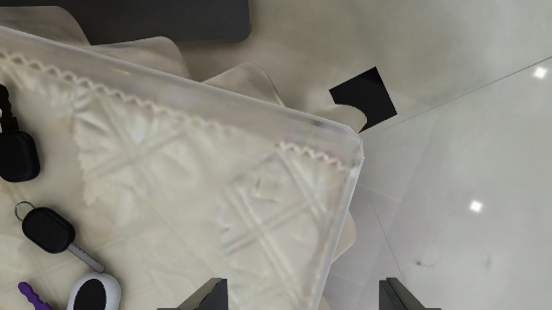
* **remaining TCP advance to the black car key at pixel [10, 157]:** 4.1in
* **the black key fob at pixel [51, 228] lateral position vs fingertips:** left: 7.1in
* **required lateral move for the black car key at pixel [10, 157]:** left
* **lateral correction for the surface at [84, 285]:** left
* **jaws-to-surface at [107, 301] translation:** left: 5.7in, down: 1.7in and forward: 4.4in
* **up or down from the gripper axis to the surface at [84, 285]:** down
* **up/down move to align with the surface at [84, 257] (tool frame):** down: 0.5in
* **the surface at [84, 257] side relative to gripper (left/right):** left
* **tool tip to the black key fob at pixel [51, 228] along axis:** 4.3in
